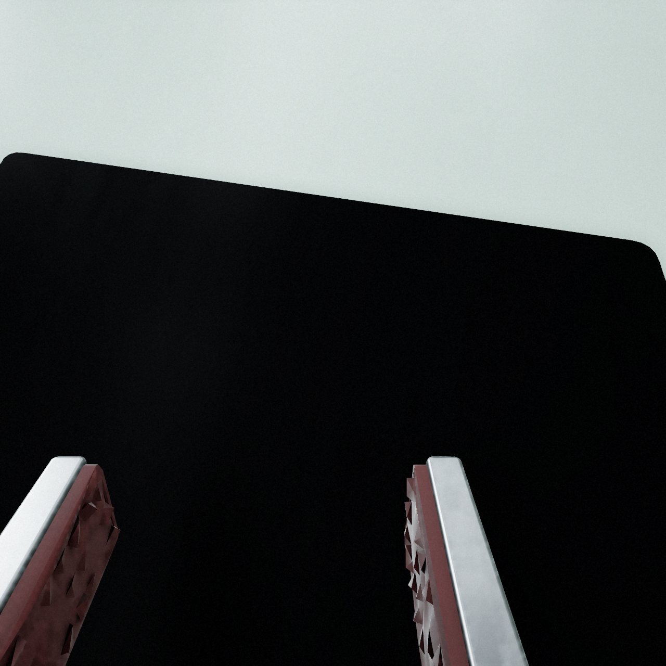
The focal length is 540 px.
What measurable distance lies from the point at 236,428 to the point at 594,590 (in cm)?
8.3

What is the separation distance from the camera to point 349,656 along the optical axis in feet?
0.342

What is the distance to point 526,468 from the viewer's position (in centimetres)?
12.2

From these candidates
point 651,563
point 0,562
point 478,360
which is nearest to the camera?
point 0,562

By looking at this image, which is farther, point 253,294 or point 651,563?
point 253,294

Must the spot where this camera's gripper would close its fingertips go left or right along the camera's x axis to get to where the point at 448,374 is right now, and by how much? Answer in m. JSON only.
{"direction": "right", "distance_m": 0.040}

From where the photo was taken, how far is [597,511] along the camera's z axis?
117mm

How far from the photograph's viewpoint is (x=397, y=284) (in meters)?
0.145

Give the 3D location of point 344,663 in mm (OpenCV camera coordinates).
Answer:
(2, 63, 104)

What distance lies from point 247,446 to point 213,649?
40 mm

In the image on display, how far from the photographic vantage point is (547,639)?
0.347 ft

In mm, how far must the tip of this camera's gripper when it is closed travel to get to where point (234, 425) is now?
39

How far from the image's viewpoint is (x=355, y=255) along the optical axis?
150 mm

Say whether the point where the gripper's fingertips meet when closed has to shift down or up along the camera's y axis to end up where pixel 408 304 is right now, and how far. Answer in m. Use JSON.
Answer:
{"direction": "up", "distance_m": 0.035}

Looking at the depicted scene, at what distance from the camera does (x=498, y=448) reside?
12.4 cm

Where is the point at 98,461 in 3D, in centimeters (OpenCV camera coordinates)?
(-5.3, 2.9, 12.3)

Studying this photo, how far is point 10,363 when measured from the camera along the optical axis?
13.4 cm

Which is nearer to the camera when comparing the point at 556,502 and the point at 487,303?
the point at 556,502

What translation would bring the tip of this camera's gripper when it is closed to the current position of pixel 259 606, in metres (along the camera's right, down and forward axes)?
(-0.003, 0.027, 0.019)

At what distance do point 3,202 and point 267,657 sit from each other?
0.142 m

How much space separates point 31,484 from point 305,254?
86mm

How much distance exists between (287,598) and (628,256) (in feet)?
0.406

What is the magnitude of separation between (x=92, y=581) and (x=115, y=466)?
0.044 metres

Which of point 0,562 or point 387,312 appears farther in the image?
point 387,312

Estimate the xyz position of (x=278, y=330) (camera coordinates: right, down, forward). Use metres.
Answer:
(-0.014, -0.001, 0.139)

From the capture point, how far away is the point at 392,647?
0.105 meters

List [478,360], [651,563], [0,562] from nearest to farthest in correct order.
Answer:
[0,562] < [651,563] < [478,360]
